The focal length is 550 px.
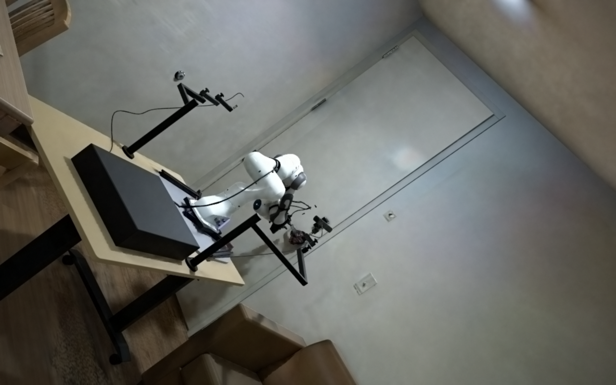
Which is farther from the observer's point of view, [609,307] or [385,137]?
[385,137]

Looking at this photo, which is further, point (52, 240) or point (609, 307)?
point (609, 307)

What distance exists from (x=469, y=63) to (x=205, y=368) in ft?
8.191

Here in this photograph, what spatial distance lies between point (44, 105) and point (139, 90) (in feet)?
4.847

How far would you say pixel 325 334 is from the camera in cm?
319.6

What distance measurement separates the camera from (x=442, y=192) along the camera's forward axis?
3291mm

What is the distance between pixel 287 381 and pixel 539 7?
2.160 metres

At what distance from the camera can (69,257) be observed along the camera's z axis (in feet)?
9.259

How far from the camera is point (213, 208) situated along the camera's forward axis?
8.269 feet

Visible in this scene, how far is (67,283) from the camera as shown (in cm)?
274.7

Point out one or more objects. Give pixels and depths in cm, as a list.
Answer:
- chair (60, 7): 239.3 cm

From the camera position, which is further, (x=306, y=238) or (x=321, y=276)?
(x=321, y=276)

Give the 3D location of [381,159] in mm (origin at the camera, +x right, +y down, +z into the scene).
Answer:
(474, -214, 3546)

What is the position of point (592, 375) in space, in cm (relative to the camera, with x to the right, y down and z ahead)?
(132.9, 85.5, 258.2)

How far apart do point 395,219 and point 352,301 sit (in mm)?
557

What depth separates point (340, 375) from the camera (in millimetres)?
2903

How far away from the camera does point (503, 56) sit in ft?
10.136

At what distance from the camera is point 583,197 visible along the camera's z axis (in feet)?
9.694
